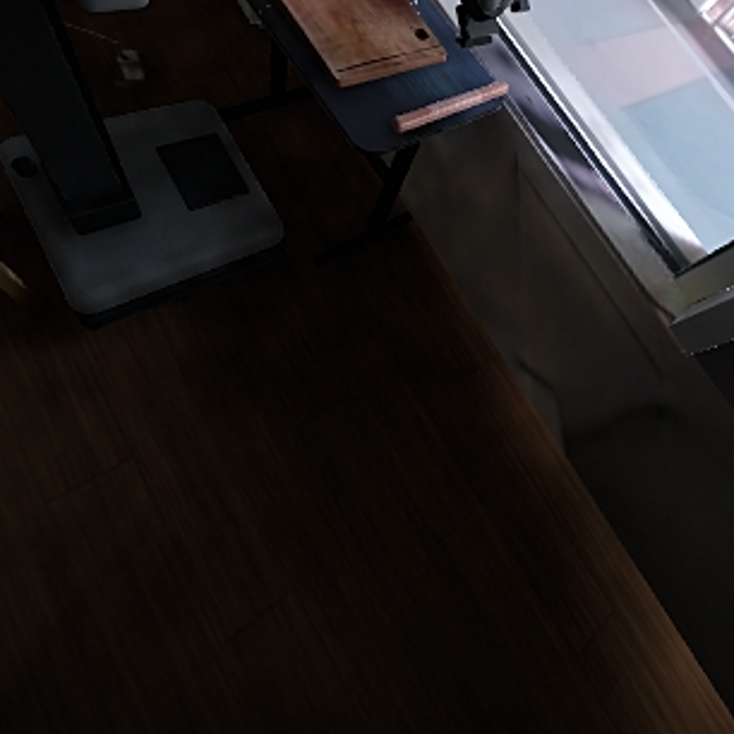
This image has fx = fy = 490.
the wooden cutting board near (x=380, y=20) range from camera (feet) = 3
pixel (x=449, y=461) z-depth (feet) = 5
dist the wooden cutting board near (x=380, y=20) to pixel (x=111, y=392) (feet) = 3
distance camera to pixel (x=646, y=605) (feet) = 5
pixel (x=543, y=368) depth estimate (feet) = 4
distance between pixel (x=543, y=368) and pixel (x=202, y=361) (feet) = 3
